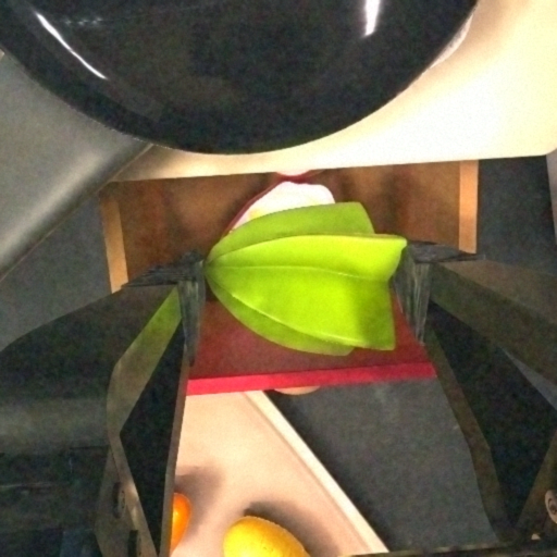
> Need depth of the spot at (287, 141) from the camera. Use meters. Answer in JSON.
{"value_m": 0.11}
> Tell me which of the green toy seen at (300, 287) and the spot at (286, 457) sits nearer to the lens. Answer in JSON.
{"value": "green toy seen at (300, 287)"}
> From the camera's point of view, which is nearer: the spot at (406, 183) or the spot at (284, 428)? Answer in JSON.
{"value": "spot at (406, 183)"}
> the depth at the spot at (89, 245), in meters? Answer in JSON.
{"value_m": 0.26}
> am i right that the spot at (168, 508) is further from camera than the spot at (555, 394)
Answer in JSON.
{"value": false}
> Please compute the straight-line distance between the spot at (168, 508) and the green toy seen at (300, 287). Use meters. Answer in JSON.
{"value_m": 0.06}
